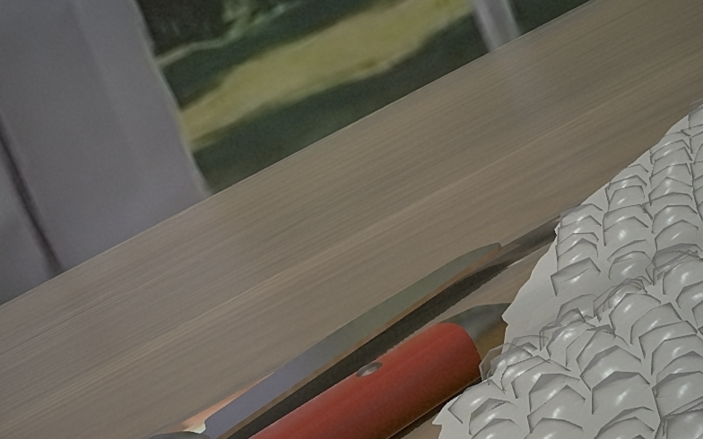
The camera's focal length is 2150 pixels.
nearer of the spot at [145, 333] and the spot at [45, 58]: The spot at [145, 333]
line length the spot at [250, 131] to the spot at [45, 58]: 7.3cm
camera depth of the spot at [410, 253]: 49.3cm
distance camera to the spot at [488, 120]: 61.1cm
